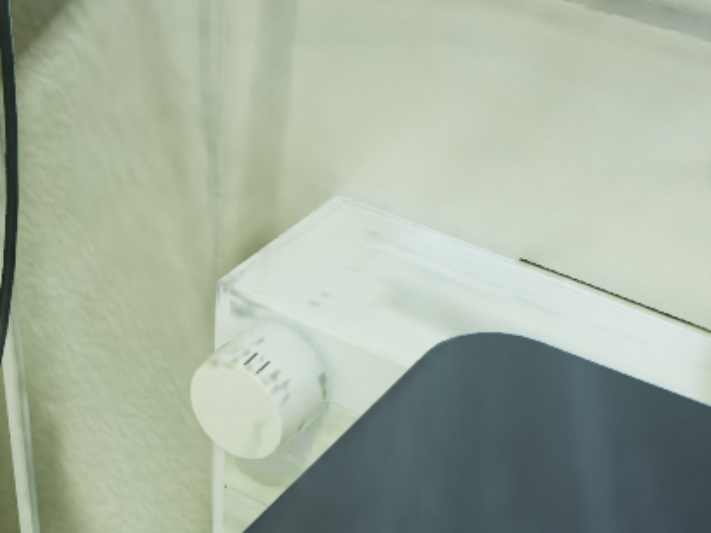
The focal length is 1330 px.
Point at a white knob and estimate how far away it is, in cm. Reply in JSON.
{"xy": [260, 385], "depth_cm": 64.9}
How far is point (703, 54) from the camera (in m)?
0.617
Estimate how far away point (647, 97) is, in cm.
64.3
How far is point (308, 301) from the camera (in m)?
0.685
